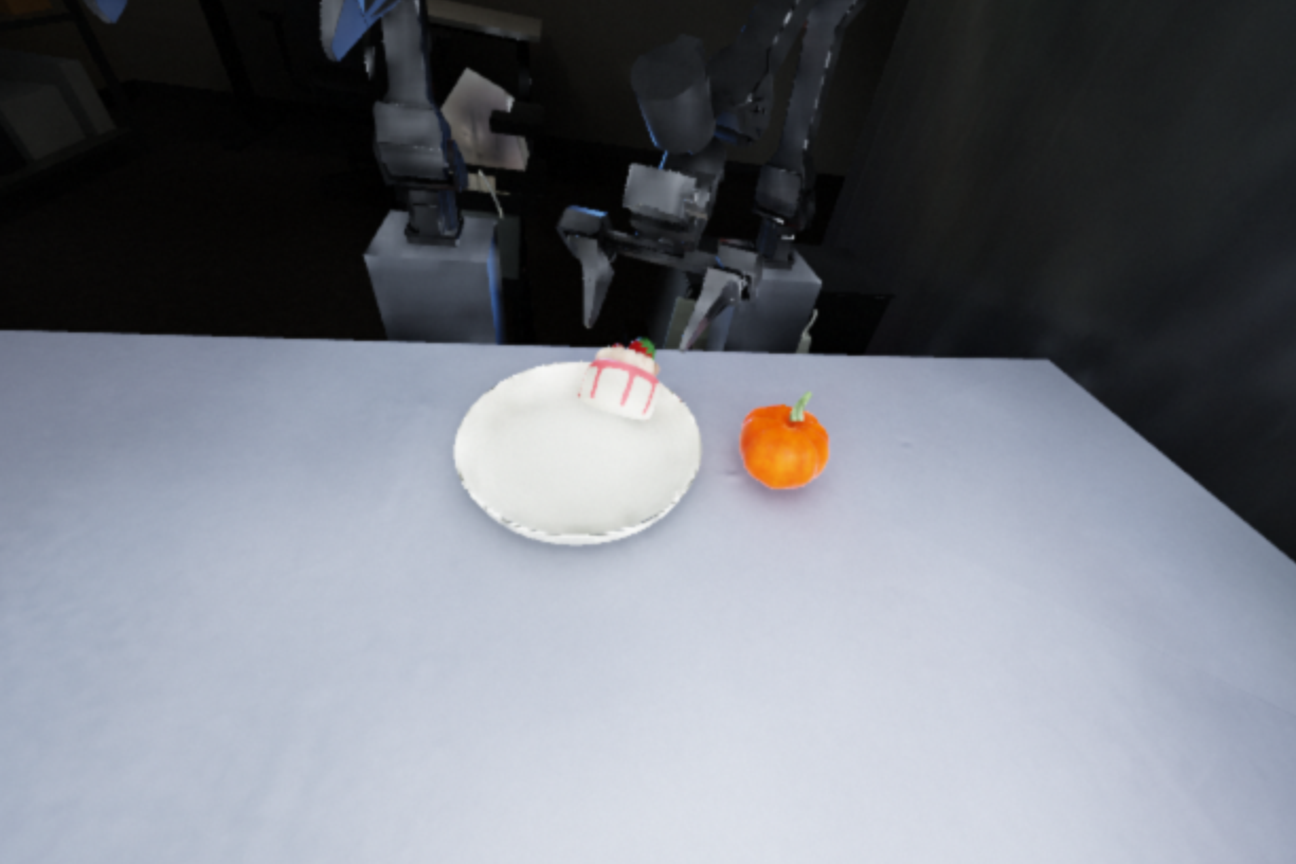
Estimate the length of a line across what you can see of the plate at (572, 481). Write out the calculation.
Physical size ≈ 19.3 cm
Edge pixels: (455, 453), (700, 453)
Apparent size = 700 − 455 = 245 px
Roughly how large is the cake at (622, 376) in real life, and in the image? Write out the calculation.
Physical size ≈ 6.7 cm
Edge pixels: (613, 412), (633, 341)
Apparent size = √((633 − 613)² + (412 − 341)²) = 74 px
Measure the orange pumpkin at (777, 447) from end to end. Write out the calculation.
Physical size ≈ 7.8 cm
Edge pixels: (741, 459), (826, 432)
Apparent size = √((826 − 741)² + (459 − 432)²) = 89 px
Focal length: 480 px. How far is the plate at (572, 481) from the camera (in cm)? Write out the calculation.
Distance from the camera = focal length × physical size / apparent size = 480 × 19.3 / 245 = 37.8 cm
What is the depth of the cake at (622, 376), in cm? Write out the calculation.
Distance from the camera = focal length × physical size / apparent size = 480 × 6.7 / 74 = 43.5 cm
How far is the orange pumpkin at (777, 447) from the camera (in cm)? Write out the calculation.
Distance from the camera = focal length × physical size / apparent size = 480 × 7.8 / 89 = 42.1 cm
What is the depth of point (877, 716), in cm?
30.5
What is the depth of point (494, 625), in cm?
30.3
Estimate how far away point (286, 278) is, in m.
1.740
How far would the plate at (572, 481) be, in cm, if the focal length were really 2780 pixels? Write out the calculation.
Distance from the camera = focal length × physical size / apparent size = 2780 × 19.3 / 245 = 219.0 cm
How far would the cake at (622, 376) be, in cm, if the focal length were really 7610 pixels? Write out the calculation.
Distance from the camera = focal length × physical size / apparent size = 7610 × 6.7 / 74 = 689.0 cm
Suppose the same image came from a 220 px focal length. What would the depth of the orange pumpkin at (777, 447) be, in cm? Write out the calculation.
Distance from the camera = focal length × physical size / apparent size = 220 × 7.8 / 89 = 19.3 cm
